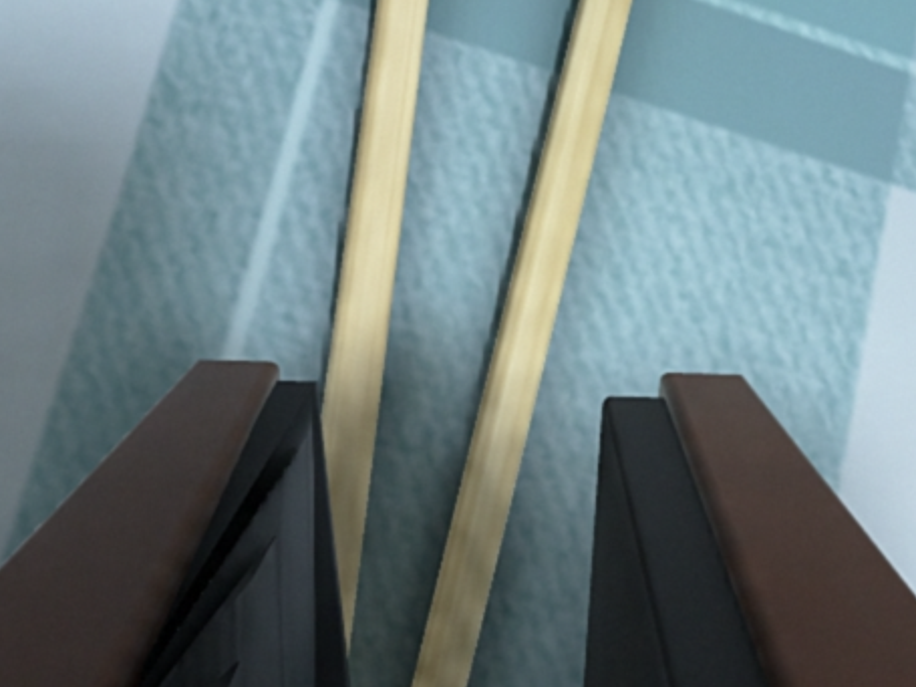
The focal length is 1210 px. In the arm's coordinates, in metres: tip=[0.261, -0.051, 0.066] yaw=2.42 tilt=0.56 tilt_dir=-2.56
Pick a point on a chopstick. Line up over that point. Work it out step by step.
Chopstick: at (544, 295)
Going straight down, the gripper lands at: (386, 604)
Error right in the picture ~ 0.012 m
Error up in the picture ~ 0.028 m
Picture right, in the arm's axes = (cos(yaw), sin(yaw)) = (cos(2.42), sin(2.42)) = (-0.751, 0.661)
Picture up, in the arm's axes = (-sin(yaw), cos(yaw)) = (-0.661, -0.751)
Move = error right * picture right + error up * picture up = 0.012 * (-0.751, 0.661) + 0.028 * (-0.661, -0.751) = (-0.028, -0.013) m
Target = tip + move = (0.261, -0.051) + (-0.028, -0.013) = (0.233, -0.064) m
Distance to move = sqrt((-0.028)**2 + (-0.013)**2) = 0.031 m
Already lined up (within 0.02 m)? 0.031 >= 0.02, so no
